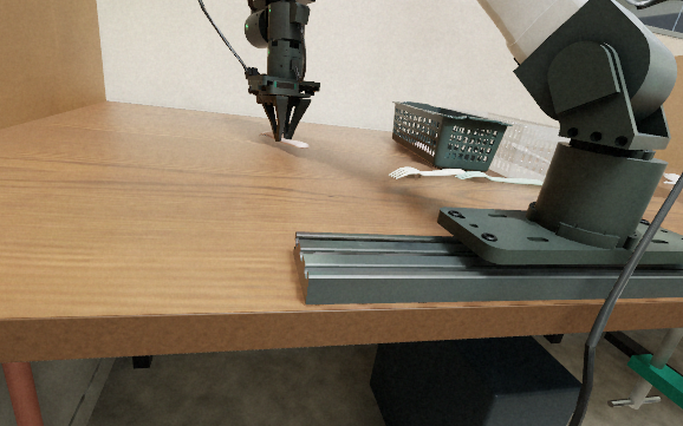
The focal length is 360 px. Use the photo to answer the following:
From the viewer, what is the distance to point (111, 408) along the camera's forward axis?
0.890m

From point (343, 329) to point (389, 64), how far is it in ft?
2.898

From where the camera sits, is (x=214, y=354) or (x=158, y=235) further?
(x=214, y=354)

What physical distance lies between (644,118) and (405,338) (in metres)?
0.231

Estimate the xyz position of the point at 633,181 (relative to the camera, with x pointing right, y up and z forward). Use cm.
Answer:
(18.0, 2.0, 22.6)

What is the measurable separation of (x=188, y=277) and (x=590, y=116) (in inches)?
10.29

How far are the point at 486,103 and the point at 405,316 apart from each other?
39.63 inches

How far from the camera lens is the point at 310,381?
3.519 ft

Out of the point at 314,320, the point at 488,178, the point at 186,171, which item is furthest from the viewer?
the point at 488,178

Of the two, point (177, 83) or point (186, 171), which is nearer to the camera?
point (186, 171)

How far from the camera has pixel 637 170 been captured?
224mm

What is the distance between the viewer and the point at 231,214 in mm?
306

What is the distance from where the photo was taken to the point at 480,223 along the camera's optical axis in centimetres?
25.0

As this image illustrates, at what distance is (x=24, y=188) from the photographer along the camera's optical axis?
29.2 centimetres

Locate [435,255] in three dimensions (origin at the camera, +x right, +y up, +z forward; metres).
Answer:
(0.065, -0.030, 0.252)

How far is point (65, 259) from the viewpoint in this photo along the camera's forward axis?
207 mm

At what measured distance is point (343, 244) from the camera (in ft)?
0.773
